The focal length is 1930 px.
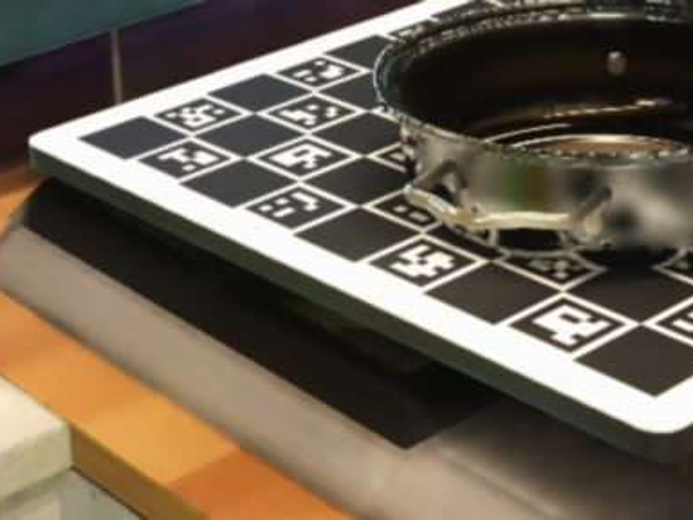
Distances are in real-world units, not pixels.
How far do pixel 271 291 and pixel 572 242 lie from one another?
0.085 meters

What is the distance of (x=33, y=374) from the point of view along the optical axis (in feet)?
1.466

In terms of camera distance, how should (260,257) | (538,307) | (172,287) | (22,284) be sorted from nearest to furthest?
1. (538,307)
2. (260,257)
3. (172,287)
4. (22,284)

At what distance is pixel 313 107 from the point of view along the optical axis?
0.482 m

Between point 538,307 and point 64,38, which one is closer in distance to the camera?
point 538,307

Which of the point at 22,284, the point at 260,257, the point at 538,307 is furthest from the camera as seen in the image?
the point at 22,284

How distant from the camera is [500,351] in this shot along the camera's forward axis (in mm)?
366

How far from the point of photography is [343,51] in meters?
0.518

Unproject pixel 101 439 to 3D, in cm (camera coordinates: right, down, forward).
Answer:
(-5.4, 3.9, 42.3)

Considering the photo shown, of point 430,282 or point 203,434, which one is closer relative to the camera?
point 430,282

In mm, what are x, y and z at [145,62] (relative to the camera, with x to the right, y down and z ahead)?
(-59, -58, 564)

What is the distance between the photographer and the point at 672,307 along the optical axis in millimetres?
379

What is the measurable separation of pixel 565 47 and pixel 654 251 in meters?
0.088

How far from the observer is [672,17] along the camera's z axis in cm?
45.3

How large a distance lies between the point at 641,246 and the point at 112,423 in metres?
0.125

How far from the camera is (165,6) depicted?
521 mm

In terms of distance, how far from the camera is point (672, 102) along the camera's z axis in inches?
18.04

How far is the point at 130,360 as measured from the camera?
448 mm

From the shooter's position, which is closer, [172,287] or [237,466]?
[237,466]

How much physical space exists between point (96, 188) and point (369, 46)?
10.3cm

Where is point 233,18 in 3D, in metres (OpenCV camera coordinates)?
(-0.034, -0.073, 0.582)

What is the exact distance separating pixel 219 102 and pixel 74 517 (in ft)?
0.374

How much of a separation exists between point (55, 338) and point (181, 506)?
0.075 m
